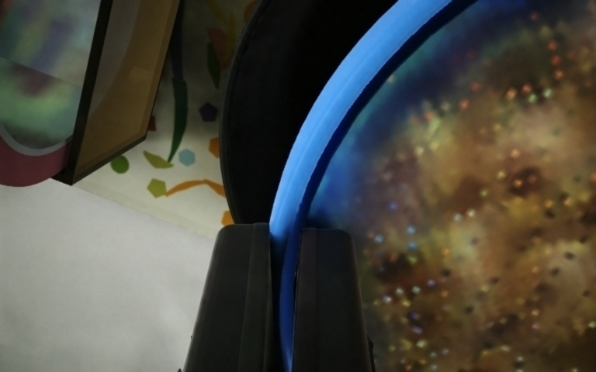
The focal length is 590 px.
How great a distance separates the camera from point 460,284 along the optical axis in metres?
0.075

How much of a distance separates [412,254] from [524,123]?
0.068ft

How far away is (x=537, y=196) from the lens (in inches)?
2.78

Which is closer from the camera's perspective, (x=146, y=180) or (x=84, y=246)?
(x=146, y=180)

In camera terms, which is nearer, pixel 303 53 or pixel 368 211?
pixel 368 211

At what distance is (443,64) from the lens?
0.066m

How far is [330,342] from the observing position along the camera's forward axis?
4.8 cm

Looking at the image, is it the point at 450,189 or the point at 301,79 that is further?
the point at 301,79

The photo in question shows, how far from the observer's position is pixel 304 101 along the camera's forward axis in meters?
0.214

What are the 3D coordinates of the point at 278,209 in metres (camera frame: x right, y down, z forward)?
(-0.002, 0.003, 0.067)

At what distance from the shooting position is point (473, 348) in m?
0.078

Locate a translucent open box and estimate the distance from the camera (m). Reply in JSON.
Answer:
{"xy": [131, 60], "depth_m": 0.190}

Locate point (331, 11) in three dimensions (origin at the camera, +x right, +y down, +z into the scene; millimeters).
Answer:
(12, -60, 202)

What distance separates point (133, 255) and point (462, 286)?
23.4 cm

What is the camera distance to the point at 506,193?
2.78 inches

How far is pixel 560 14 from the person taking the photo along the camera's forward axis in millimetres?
64

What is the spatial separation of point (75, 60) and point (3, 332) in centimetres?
18.7

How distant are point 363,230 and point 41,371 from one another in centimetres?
30.0
